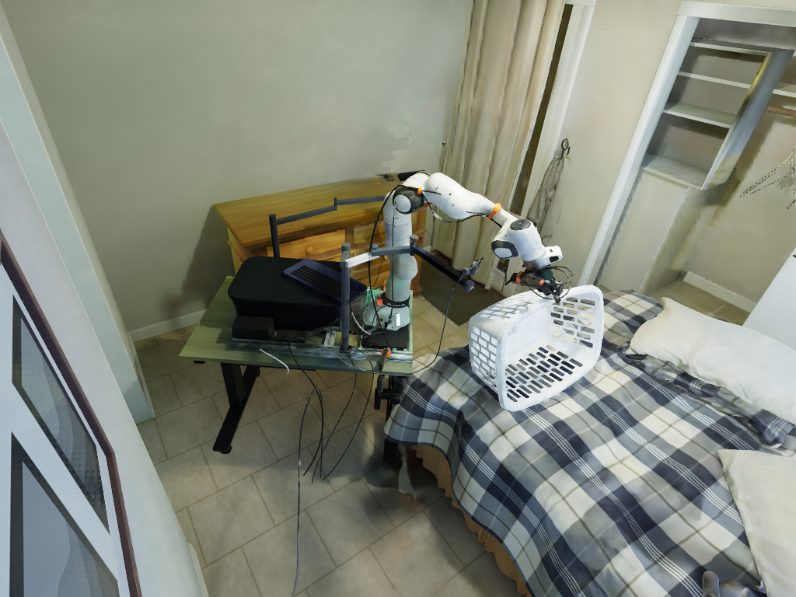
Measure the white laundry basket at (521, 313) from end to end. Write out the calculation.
Real span: about 59.2 cm
Edges: (473, 371), (603, 315)
Span in the image = sqrt((603 - 473)^2 + (371 - 315)^2) = 142 px
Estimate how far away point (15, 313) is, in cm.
46.8
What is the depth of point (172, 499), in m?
2.09
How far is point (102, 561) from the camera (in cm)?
47.7
